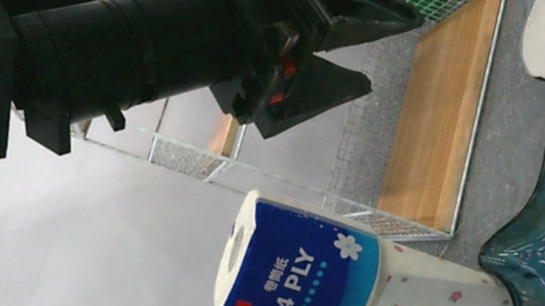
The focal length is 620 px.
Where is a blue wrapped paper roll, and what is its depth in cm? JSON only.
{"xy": [303, 262], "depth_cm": 47.7}
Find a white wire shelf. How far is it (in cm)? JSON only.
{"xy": [415, 236], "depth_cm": 70.0}
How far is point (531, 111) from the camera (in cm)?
57.0
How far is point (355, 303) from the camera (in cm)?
48.2
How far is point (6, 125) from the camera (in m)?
0.288
